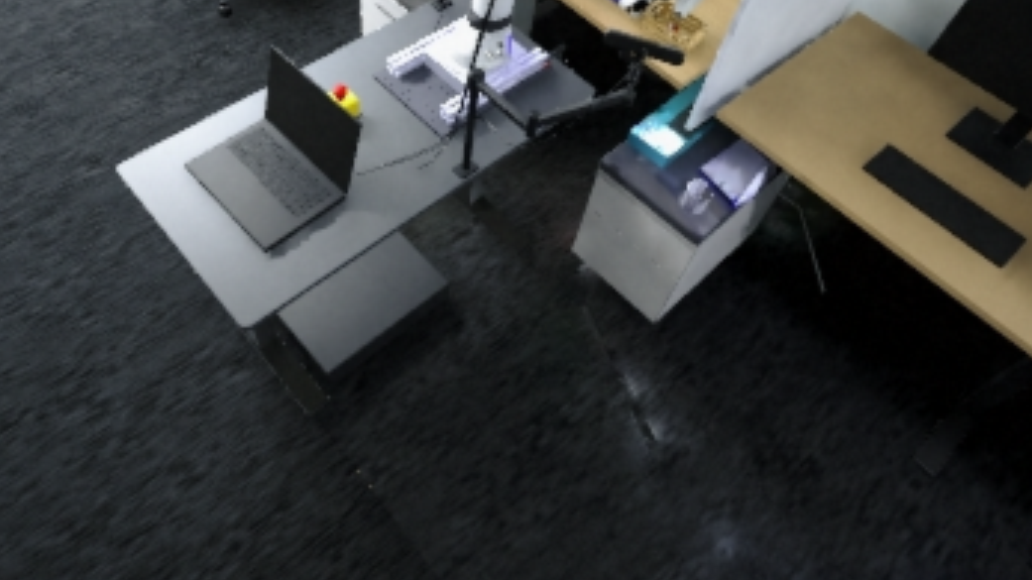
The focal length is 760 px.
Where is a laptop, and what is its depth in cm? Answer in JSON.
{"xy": [263, 197], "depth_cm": 189.6}
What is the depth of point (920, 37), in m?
2.401
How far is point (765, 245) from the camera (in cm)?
280.0
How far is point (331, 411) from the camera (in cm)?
232.6
